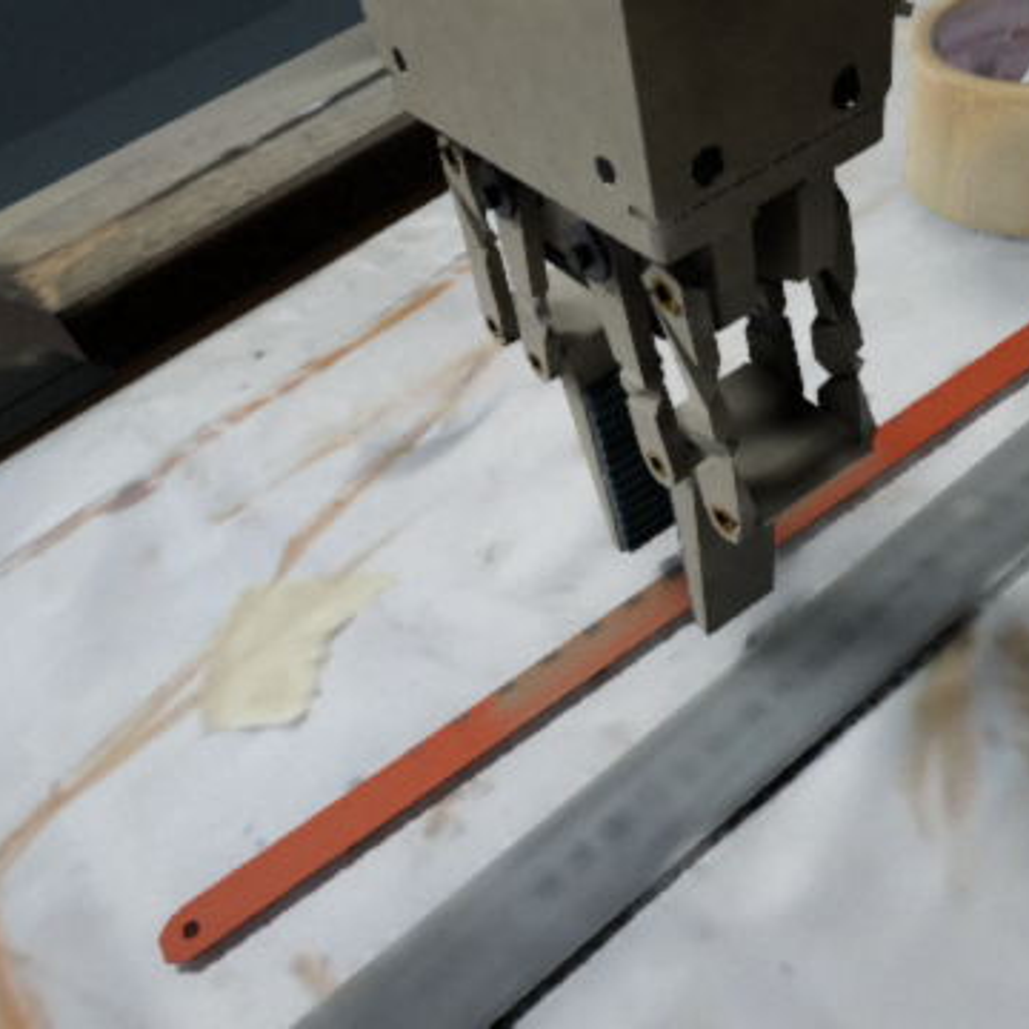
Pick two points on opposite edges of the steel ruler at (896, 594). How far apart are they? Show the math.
True size ≈ 2.7 cm
Edges: (864, 554), (932, 637)
Apparent size = √((932 − 864)² + (637 − 554)²) = 107 px
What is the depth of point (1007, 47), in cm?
33.8
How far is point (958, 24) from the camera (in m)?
0.33
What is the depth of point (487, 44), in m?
0.13
